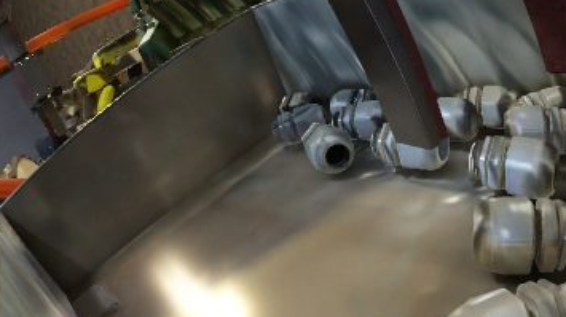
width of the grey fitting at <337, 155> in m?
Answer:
0.033 metres
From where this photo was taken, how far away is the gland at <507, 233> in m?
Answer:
0.109 metres
